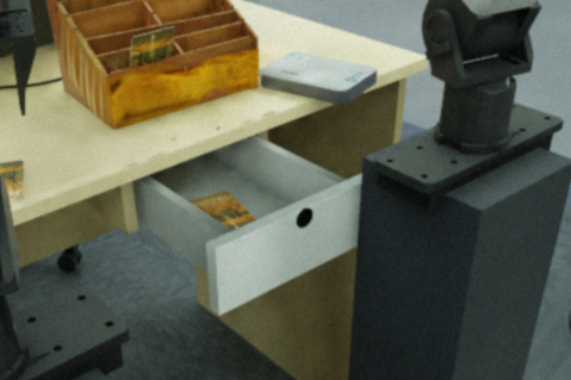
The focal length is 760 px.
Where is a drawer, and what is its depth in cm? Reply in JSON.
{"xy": [244, 269], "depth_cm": 73.3}
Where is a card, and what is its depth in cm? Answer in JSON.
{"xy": [165, 38], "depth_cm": 85.3}
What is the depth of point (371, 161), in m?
0.749
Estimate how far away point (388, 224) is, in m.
0.765
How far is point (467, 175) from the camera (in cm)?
69.0
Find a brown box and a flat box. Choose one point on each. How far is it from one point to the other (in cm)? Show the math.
Brown box: pixel (99, 27), depth ~ 91.2 cm
Flat box: pixel (306, 72), depth ~ 93.2 cm
Offset across the image ~ 25.4 cm
Depth offset = 93.2 - 91.2 = 2.0 cm
Total distance = sqrt(offset across the image**2 + depth offset**2) = sqrt(25.4**2 + 2.0**2) = 25.5 cm
